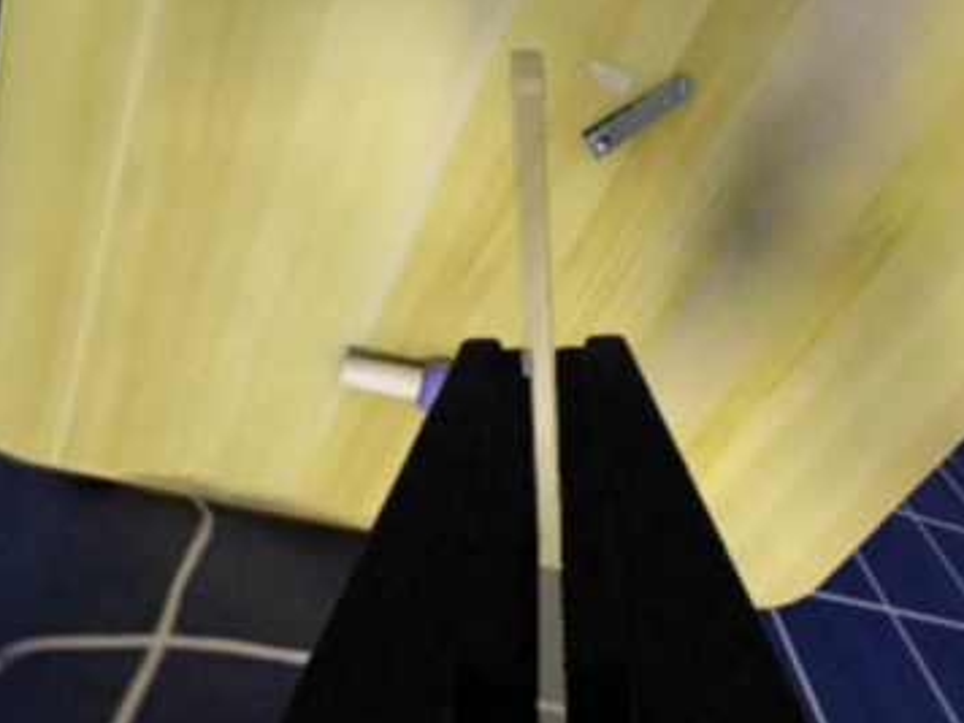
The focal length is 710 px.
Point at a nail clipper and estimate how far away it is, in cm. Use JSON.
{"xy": [616, 128], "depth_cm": 33.3}
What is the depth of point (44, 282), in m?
0.347
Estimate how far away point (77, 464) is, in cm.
40.9
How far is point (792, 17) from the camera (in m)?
0.327
